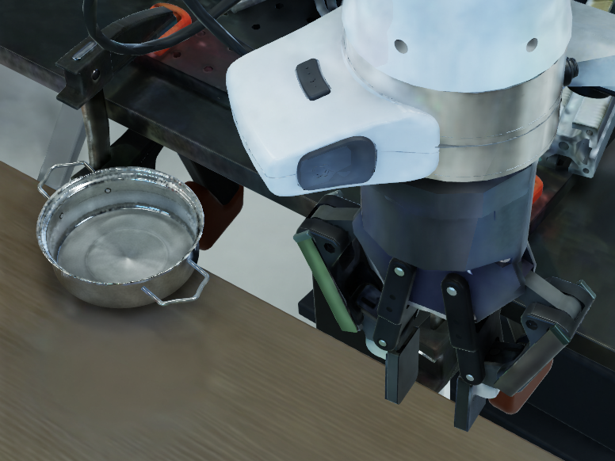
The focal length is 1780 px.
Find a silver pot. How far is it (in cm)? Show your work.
Pixel: (106, 225)
Edges: (36, 234), (201, 234)
Apparent span = 201 − 36 = 165 px
Physical span ≈ 9.8 cm
Distance = focal length × physical span / apparent span = 1780 × 9.8 / 165 = 105.7 cm
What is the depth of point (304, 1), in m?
1.17
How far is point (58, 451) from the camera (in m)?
1.01
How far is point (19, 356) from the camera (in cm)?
104.7
